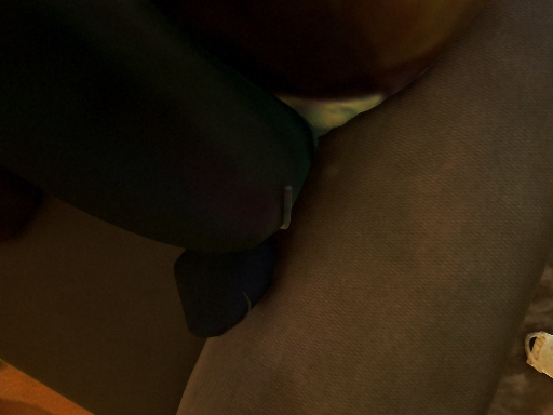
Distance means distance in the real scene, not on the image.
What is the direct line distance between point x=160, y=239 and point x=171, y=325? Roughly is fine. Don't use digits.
Sixteen inches.
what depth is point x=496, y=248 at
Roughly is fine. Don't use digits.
Ten inches.
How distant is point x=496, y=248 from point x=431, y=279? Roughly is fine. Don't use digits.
Two inches.
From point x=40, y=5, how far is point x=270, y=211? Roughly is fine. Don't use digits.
Six inches.
